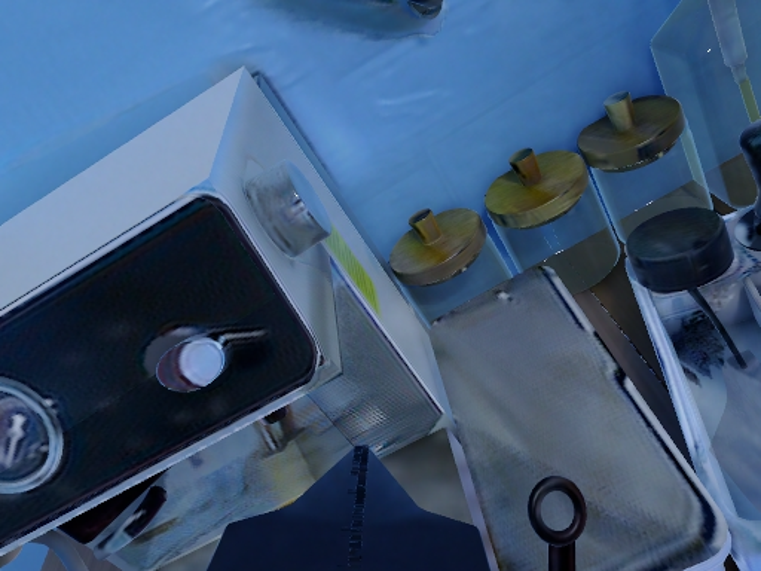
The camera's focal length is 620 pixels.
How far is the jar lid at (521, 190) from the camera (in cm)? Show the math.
True size ≈ 9.1 cm
Edge pixels: (486, 208), (584, 159)
Size in the image = √((584 − 486)² + (208 − 159)²) = 110 px
Distance = focal length × true size ÷ size in the image = 620 × 9.1 ÷ 110 = 51.3 cm
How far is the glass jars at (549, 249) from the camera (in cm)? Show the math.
True size ≈ 9.0 cm
Edge pixels: (514, 264), (610, 224)
Size in the image = √((610 − 514)² + (264 − 224)²) = 104 px
Distance = focal length × true size ÷ size in the image = 620 × 9.0 ÷ 104 = 53.7 cm
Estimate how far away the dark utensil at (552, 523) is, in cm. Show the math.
True size ≈ 1.9 cm
Edge pixels: (530, 523), (585, 523)
Size in the image = 585 − 530 = 55 px
Distance = focal length × true size ÷ size in the image = 620 × 1.9 ÷ 55 = 21.4 cm
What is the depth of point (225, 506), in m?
0.476
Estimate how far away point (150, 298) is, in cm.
25.7
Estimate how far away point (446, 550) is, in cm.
5.5
